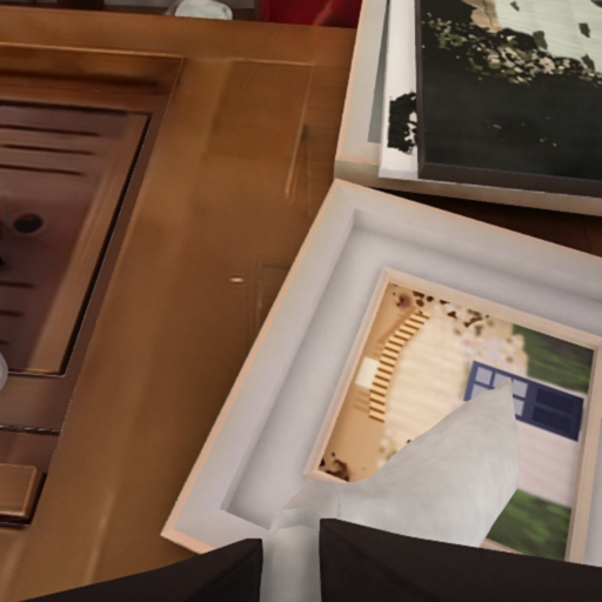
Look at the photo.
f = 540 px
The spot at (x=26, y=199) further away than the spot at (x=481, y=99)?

yes

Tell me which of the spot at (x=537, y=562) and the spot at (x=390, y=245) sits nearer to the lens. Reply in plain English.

Between the spot at (x=537, y=562) and the spot at (x=390, y=245), the one closer to the camera is the spot at (x=537, y=562).

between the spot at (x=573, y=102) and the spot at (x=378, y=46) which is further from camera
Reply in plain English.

Of the spot at (x=573, y=102) and the spot at (x=378, y=46), the one farther from the camera is the spot at (x=378, y=46).

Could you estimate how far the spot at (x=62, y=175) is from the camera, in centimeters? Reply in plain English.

Measured from the camera, the spot at (x=62, y=175) is 50 centimeters away.

